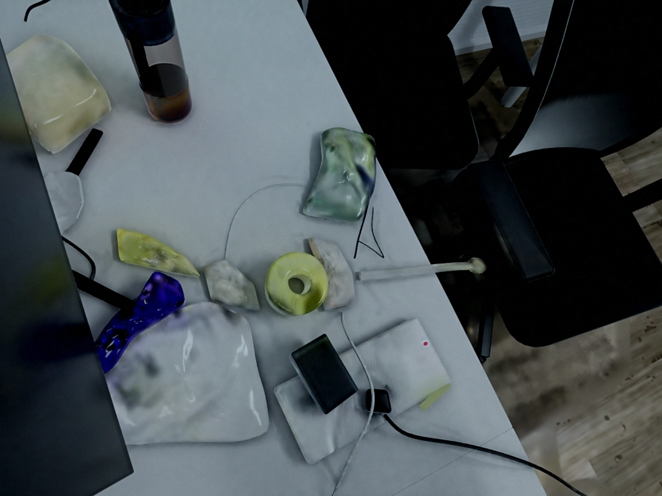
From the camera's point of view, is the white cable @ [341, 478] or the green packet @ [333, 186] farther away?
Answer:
green packet
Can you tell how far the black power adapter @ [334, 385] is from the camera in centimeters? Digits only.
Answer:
49.1
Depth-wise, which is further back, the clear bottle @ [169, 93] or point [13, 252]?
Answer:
clear bottle @ [169, 93]
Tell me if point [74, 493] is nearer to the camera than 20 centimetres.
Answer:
no
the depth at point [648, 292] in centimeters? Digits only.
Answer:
104.0
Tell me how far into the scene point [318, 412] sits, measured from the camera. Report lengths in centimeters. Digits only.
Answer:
51.5
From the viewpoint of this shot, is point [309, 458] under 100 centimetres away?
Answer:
yes
